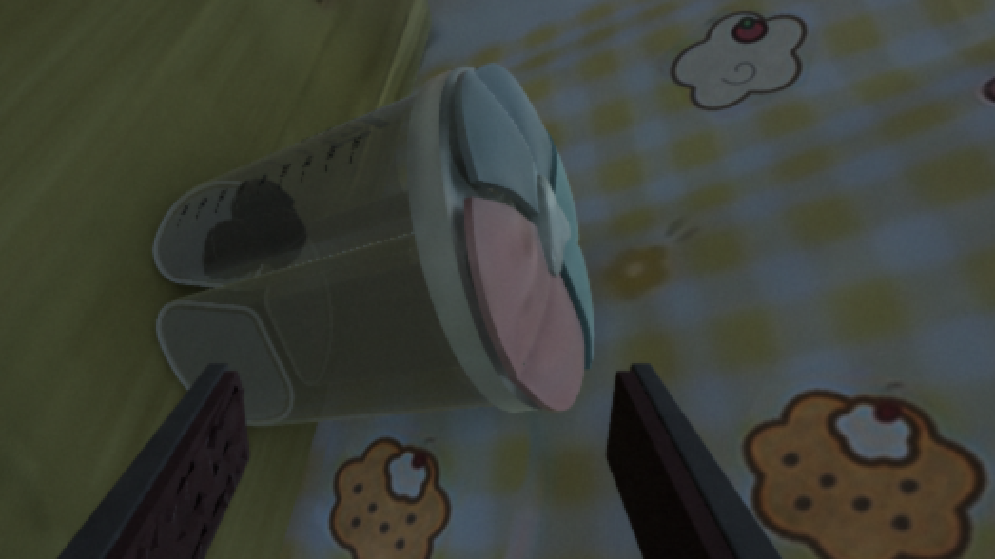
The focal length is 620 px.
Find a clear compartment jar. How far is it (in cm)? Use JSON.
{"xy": [343, 274], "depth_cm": 20.6}
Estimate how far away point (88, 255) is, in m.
0.231
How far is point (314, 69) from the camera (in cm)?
39.8
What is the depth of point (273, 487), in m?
0.290
